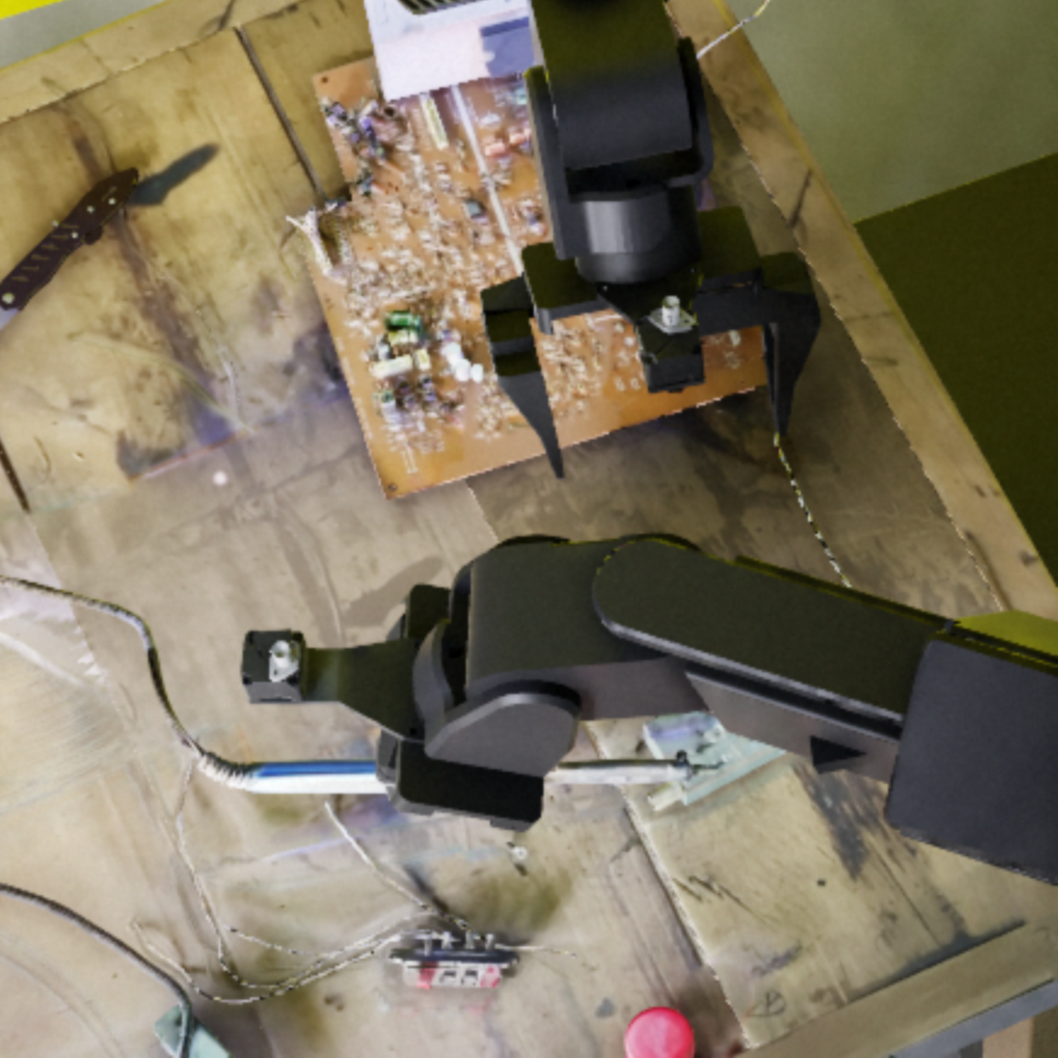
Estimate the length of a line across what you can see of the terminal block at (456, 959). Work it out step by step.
Real size ~ 5.9 cm
Endpoints: (388, 959), (518, 959)
Apparent size = 518 - 388 = 130 px
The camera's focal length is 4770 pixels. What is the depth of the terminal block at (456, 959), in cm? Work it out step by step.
Distance from the camera = focal length * real size / apparent size = 4770 * 5.9 / 130 = 216.5 cm
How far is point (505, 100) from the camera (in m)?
2.353
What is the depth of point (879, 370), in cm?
226.8
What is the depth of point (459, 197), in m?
2.330
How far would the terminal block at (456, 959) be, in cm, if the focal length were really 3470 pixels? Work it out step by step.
Distance from the camera = focal length * real size / apparent size = 3470 * 5.9 / 130 = 157.5 cm
